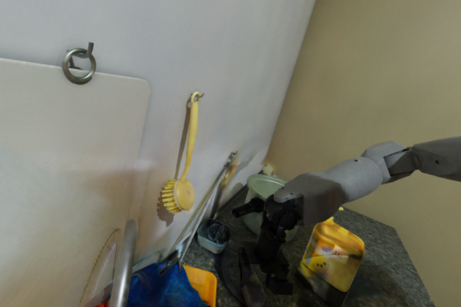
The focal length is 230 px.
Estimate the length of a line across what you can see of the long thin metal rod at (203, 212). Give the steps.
Physical span: about 37.9 cm
Opposite edges: (178, 268), (229, 155)
Span in pixels = sqrt((229 - 178)^2 + (268 - 155)^2) = 124 px
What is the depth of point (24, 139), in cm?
21.4
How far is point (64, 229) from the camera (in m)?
0.282
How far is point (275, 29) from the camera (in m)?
0.845
